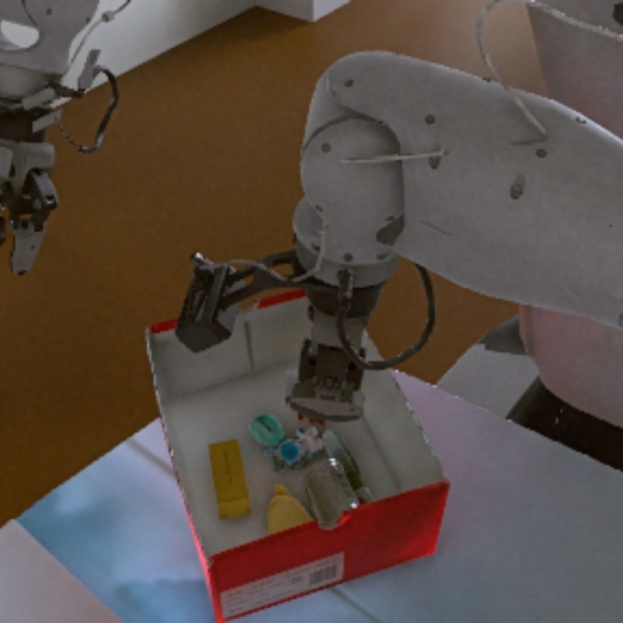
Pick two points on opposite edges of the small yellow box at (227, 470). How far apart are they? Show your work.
Physical span ~ 7.3 cm
Opposite edges: (223, 441), (235, 516)
Span in the image = sqrt((235 - 223)**2 + (516 - 441)**2) = 76 px
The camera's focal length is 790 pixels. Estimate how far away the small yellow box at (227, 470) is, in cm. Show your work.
Distance from the camera = focal length * physical span / span in the image = 790 * 7.3 / 76 = 75.9 cm
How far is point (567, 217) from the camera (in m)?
0.378
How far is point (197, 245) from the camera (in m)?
2.231
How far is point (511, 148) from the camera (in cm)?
39.1
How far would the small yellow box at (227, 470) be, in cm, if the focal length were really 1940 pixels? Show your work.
Distance from the camera = focal length * physical span / span in the image = 1940 * 7.3 / 76 = 186.3 cm
